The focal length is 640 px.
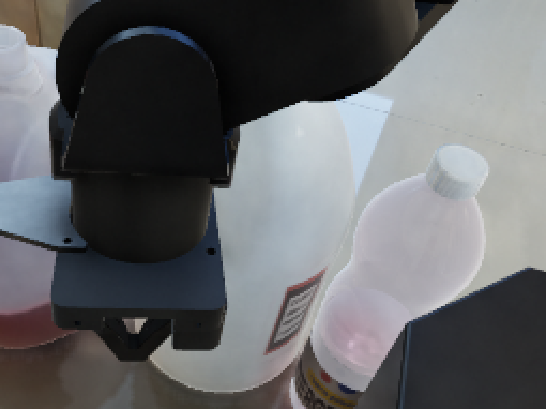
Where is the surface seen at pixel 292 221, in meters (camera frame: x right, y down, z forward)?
(0.011, 0.011, 0.402)

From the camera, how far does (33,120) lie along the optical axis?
1.374ft

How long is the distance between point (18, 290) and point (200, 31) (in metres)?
0.346

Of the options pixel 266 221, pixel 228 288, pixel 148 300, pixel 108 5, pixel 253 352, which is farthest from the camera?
pixel 253 352

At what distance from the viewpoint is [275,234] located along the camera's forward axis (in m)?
0.402

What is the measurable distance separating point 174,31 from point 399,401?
0.617ft

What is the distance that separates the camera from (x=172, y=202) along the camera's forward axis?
229 mm

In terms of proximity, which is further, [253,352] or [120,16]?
[253,352]

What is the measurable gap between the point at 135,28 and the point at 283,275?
264 mm

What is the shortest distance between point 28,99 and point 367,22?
299 millimetres

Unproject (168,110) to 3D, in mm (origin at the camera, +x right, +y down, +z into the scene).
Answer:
(-32, -28, 192)

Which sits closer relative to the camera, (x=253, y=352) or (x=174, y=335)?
(x=174, y=335)

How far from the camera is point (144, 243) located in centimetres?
23.8

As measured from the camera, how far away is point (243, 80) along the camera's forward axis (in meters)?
0.199

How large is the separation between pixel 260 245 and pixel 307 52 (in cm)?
22.0

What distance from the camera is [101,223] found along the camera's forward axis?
234mm

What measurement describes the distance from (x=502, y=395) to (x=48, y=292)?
338mm

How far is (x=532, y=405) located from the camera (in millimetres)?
292

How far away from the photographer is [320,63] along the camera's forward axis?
19.9 cm

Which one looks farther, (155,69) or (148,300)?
(148,300)

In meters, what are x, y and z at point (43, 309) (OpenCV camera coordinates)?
(-0.183, 0.084, 0.492)

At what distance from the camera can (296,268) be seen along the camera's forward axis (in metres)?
0.421

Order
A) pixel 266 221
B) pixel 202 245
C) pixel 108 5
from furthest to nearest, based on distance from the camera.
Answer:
pixel 266 221, pixel 202 245, pixel 108 5
